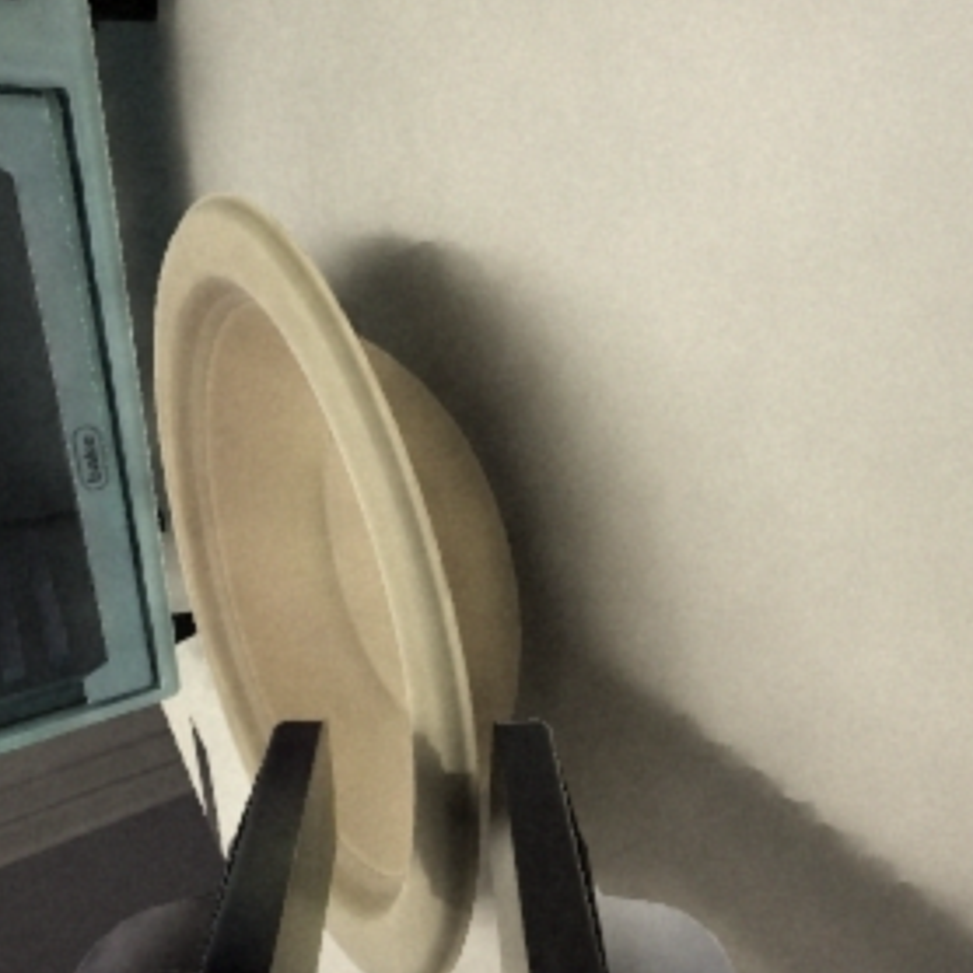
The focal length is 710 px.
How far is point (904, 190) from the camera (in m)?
0.065
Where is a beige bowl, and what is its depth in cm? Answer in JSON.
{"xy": [278, 463], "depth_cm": 20.1}
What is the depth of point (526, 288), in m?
0.112
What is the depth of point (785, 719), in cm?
8.8
